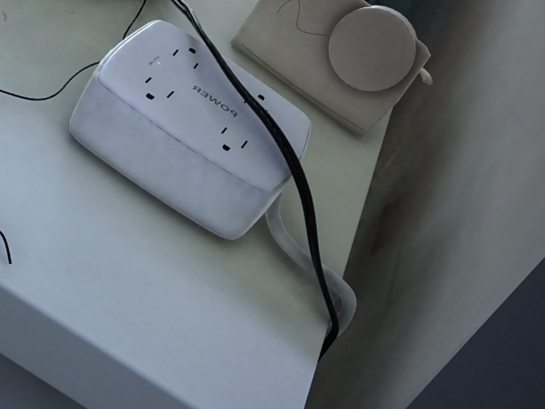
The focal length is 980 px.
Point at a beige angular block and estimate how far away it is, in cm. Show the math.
Pixel: (381, 47)
Edge pixels: (297, 91), (363, 0)
Apparent size = √((363 - 297)² + (91 - 0)²) = 112 px
Real size ≈ 7.1 cm
Depth = focal length × real size / apparent size = 980 × 7.1 / 112 = 62.1 cm
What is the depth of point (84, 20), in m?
0.59
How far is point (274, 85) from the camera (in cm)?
62.8
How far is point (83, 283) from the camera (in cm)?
42.6
